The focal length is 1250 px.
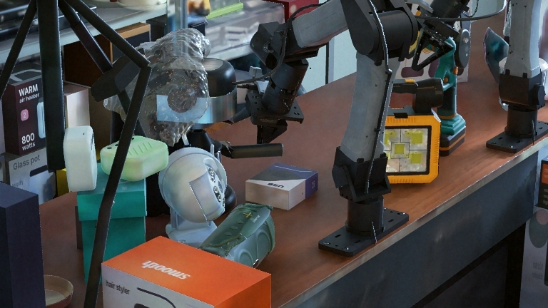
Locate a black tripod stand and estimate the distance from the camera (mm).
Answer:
(102,91), 1975 mm

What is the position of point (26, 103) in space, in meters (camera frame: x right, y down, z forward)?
(-0.713, -0.145, 3.608)

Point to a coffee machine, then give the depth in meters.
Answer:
(260,148), 2.303 meters

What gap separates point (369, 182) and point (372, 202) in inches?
1.43

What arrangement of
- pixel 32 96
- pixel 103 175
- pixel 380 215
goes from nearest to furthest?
pixel 103 175
pixel 380 215
pixel 32 96

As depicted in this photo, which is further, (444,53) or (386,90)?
(444,53)

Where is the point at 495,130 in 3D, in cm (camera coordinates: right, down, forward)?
(47.9, -5.2, 271.2)

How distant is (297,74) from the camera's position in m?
2.265

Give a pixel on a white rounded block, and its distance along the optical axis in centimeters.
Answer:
(79, 180), 191.8 centimeters

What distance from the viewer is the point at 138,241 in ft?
6.519

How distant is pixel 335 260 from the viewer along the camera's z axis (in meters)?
2.092

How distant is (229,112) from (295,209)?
22.9cm

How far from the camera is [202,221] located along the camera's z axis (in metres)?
2.035

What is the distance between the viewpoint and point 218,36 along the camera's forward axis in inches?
165.38

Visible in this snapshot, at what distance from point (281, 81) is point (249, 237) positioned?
1.273 feet

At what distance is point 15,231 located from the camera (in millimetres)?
1649

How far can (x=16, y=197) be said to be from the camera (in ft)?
5.447

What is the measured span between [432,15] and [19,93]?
1641mm

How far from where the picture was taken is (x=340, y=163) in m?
2.149

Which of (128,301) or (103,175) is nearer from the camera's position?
(128,301)
